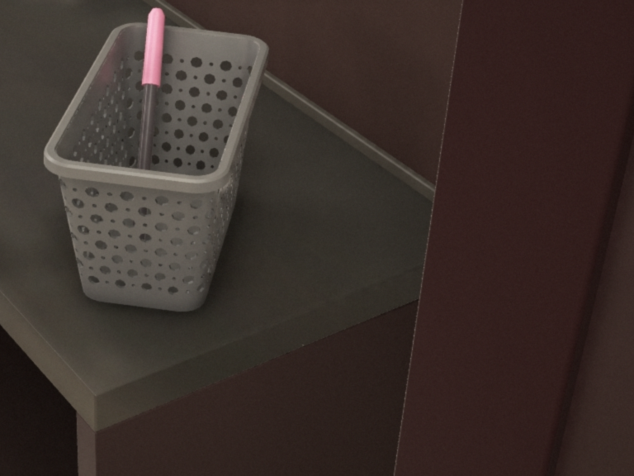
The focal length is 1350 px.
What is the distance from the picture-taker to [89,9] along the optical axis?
113.1 centimetres

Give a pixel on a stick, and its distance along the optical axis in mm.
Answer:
(148,125), 845 mm

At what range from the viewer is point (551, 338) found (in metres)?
0.452

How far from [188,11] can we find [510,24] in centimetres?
71.2

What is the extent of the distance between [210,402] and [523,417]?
13.37 inches

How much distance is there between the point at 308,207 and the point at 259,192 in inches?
1.42

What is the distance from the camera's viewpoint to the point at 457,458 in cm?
51.6

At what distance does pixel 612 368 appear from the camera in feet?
1.450

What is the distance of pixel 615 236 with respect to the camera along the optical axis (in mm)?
424

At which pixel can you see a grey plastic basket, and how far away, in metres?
(175,195), 0.726 metres

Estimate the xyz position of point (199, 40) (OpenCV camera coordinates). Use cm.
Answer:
(-7.6, -12.6, 86.6)

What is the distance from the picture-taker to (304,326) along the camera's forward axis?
806 millimetres

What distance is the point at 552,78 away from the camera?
41.7 centimetres

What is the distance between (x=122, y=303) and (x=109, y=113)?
0.125m

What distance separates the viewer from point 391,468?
944 millimetres

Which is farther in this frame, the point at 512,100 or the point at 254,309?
the point at 254,309

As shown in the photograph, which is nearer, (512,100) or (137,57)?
(512,100)

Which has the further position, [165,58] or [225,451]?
[165,58]

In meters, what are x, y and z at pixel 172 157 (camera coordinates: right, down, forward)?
(-0.096, -0.054, 0.897)
